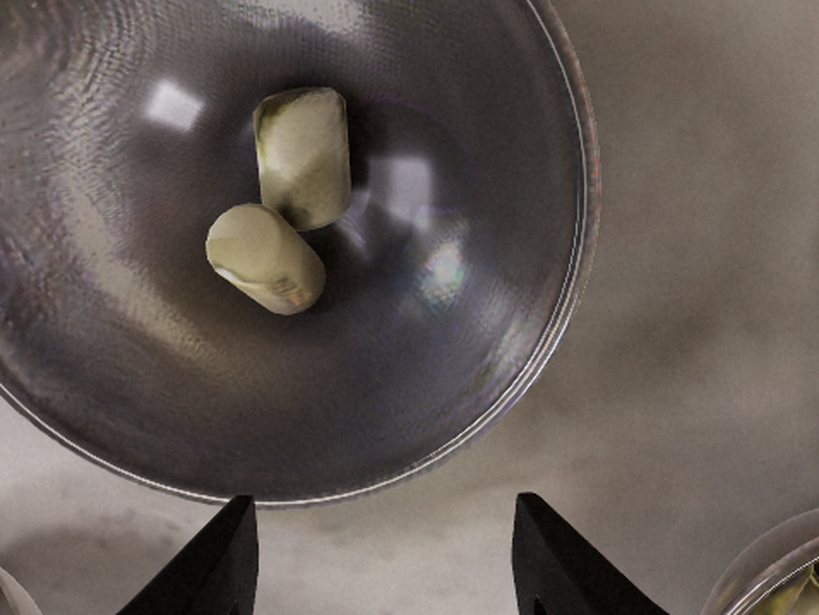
### You're looking through the wrist camera. How would you move to aim straight at the spot at pixel (513, 338), in millimeters?
right 30 millimeters, up 2 millimeters

### how far r the fingers from the spot at pixel (273, 321)
I need it in millimeters.
approx. 99 millimeters

### How far ahead, along the approach direction, is the spot at pixel (513, 338) from the gripper fingers, in millimeters?
approx. 55 millimeters

